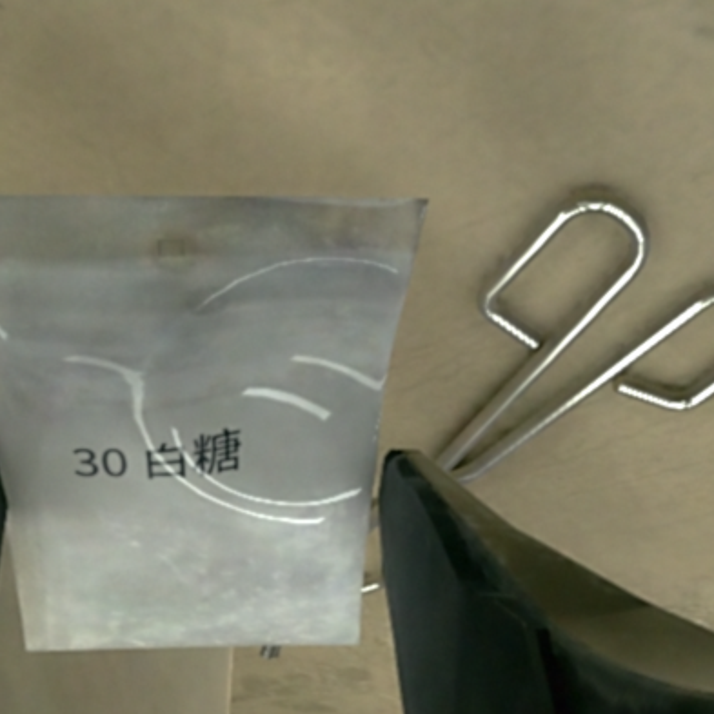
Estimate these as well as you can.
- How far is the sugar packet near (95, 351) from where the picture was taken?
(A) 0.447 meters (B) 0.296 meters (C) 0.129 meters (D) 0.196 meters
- (C) 0.129 meters
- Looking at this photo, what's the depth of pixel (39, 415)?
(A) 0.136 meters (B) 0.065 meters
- (A) 0.136 meters
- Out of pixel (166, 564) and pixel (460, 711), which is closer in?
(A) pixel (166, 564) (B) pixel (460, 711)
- (B) pixel (460, 711)
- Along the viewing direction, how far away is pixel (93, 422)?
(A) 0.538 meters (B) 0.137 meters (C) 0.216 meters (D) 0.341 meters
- (B) 0.137 meters
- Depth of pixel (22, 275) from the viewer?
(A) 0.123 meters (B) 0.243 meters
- (A) 0.123 meters
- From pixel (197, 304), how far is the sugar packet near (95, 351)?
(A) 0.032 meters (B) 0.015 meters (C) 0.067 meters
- (B) 0.015 meters
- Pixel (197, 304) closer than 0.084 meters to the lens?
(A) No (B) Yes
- (A) No
